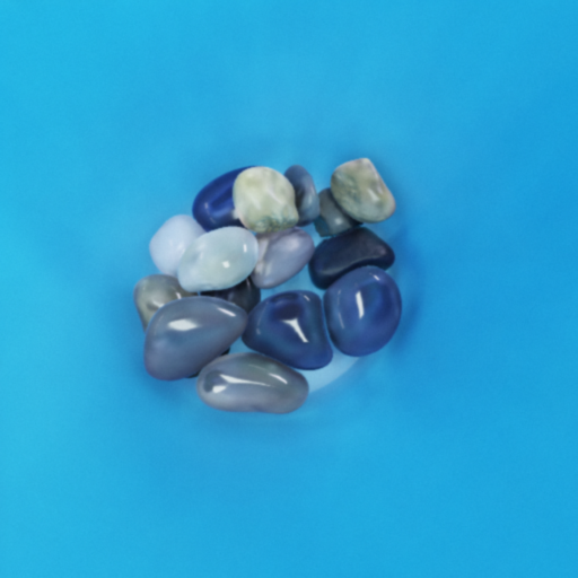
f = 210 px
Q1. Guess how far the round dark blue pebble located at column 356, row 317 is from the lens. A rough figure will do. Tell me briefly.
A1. Roughly 11 cm from the viewpoint.

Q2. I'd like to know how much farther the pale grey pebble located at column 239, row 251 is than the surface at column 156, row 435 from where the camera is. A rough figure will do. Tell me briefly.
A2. Roughly 3 cm farther from the camera.

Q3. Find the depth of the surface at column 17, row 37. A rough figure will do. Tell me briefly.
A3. 7 cm, roughly.

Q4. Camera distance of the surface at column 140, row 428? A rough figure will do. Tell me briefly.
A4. Its depth is about 8 cm.

